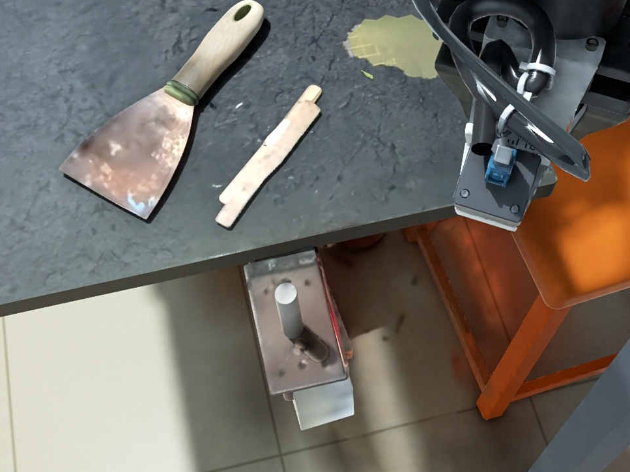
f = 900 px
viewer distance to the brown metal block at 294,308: 21.6 inches
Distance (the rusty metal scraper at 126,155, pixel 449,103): 9.3 inches
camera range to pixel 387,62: 26.6 inches
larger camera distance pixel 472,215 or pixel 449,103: pixel 449,103
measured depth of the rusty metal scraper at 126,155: 24.9 inches
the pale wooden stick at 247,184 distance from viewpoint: 24.5 inches
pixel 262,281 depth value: 23.9 inches
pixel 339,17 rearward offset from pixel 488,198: 12.9 inches
